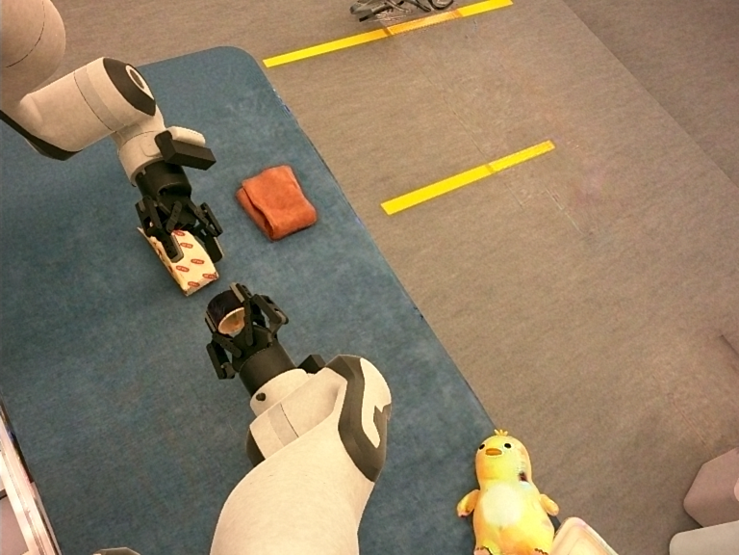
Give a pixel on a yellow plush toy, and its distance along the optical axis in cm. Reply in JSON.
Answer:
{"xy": [498, 515], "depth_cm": 94.3}

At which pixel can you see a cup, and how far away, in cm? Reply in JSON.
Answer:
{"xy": [224, 302], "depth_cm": 87.9}

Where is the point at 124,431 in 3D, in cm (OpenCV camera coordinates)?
(-39.4, 24.7, 97.3)

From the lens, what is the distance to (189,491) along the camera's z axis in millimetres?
953

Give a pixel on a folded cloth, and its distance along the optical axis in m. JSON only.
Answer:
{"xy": [273, 198], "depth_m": 1.223}

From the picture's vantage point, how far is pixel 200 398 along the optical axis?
102.4 cm

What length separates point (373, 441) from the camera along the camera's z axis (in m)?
0.562

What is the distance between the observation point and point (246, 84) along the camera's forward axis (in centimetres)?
137.1

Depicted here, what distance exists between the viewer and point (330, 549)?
38.9 centimetres

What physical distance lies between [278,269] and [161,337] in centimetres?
25.1

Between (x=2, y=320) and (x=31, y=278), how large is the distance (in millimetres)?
85

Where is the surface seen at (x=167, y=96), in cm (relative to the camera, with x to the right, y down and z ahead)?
(-43.5, -38.9, 130.5)

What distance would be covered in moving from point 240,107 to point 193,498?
81.9 centimetres

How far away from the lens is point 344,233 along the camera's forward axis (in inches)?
48.94

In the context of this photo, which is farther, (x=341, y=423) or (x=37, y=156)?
(x=37, y=156)

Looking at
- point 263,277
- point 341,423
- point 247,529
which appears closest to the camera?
point 247,529

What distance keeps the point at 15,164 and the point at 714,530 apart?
6.490 feet

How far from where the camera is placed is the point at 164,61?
4.423ft

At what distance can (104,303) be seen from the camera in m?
1.063

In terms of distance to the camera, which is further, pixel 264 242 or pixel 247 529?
pixel 264 242
